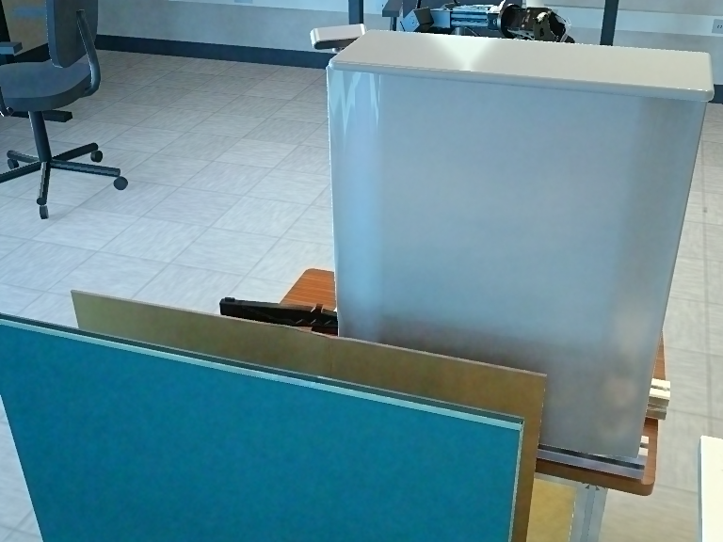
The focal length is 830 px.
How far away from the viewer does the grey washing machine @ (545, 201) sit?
About 875 millimeters

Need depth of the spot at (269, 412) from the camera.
About 927 millimeters

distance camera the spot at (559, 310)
About 928 millimeters

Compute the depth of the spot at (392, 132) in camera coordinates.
About 895 millimeters

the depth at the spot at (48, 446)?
About 1092 millimeters

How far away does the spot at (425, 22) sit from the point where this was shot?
About 1331 millimeters

